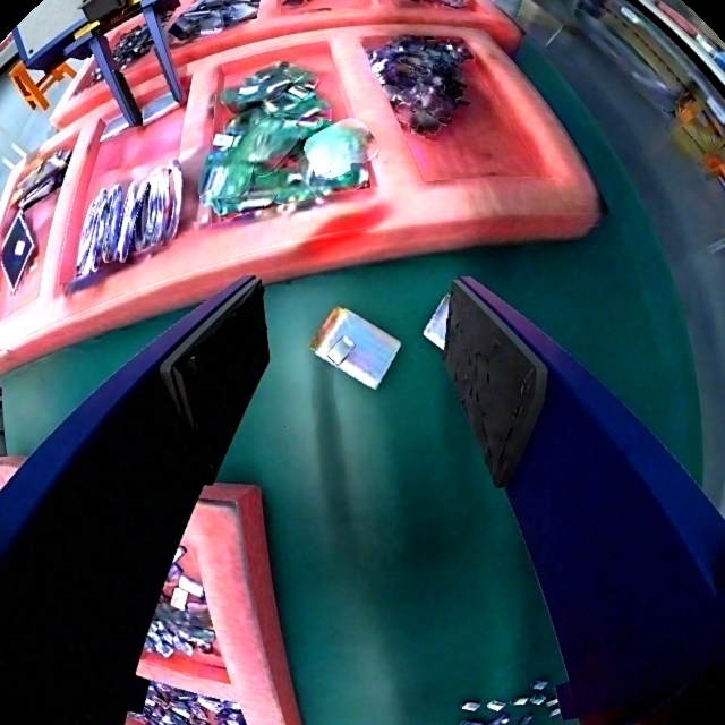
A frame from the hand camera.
> Between the dark flat square seen at (15, 256) and the small rectangular block seen at (378, 352), what's the distance?
A. 300 millimetres
B. 424 millimetres
A
> Which is farther away in this picture, the spot at (120, 104) or the spot at (382, 9)?
A. the spot at (382, 9)
B. the spot at (120, 104)
A
> depth from camera for the small rectangular block seen at (378, 352)
A. 107 millimetres
B. 256 millimetres
C. 70 millimetres
D. 166 millimetres
D
> So how far away from us is the spot at (212, 18) in this picture?
A. 166 millimetres
B. 104 millimetres
A
> The spot at (80, 298) to the spot at (120, 104), how far?
A. 150 millimetres
B. 70 millimetres
C. 103 millimetres
D. 219 millimetres
A
> I need to know which is nearer the camera, the spot at (80, 298) or the spot at (57, 363).
A. the spot at (80, 298)
B. the spot at (57, 363)
A
> Tell me how far it is between the spot at (212, 18) and the spot at (382, 9).
A. 158 millimetres
B. 57 millimetres
C. 263 millimetres
D. 95 millimetres
A
